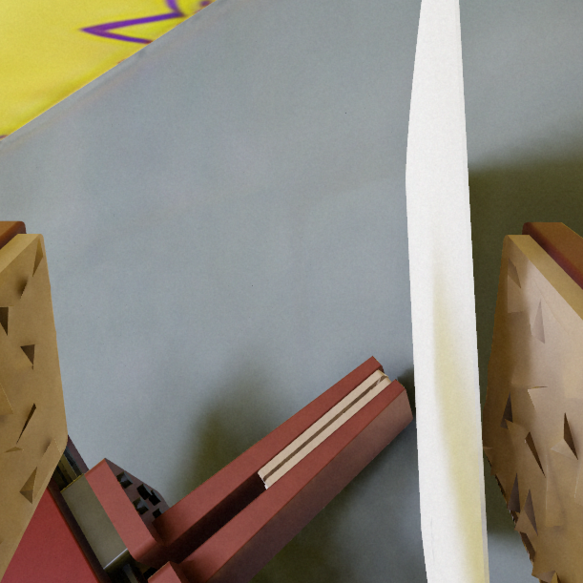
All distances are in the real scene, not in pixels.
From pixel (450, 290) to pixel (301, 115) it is 17.0 centimeters.
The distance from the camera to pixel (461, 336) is 6.3 centimeters.
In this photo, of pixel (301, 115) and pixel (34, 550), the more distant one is pixel (301, 115).
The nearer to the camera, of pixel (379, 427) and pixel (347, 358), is pixel (379, 427).
